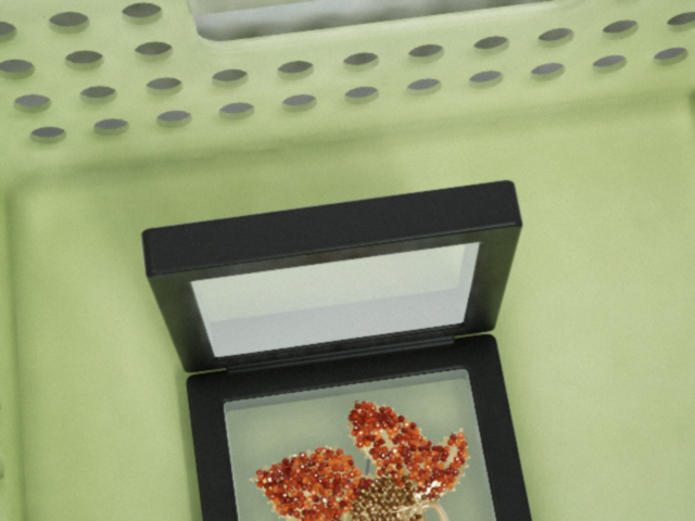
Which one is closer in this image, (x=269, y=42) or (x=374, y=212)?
(x=374, y=212)

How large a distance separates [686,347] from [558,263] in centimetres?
3.6

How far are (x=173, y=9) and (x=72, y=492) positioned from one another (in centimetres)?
11.2

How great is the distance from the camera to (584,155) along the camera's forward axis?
1.214ft

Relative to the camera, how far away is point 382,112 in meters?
0.362

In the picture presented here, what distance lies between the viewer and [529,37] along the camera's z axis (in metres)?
0.339

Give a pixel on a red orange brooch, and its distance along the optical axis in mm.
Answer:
[317, 488], 328 mm

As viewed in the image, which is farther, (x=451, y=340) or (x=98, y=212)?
(x=98, y=212)

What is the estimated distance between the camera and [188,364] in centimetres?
33.4

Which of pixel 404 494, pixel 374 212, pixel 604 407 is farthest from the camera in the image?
pixel 604 407

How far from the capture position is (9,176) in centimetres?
36.2

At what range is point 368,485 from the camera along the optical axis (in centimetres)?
32.8

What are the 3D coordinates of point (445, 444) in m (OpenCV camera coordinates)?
(0.021, 0.040, 0.332)

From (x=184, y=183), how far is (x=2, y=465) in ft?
0.268

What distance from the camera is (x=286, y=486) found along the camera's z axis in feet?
1.080

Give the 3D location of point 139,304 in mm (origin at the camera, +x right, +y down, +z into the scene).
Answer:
(-49, 10, 358)

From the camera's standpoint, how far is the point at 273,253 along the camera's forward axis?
28.0 centimetres

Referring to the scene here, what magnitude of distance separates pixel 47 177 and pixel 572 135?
12.8cm
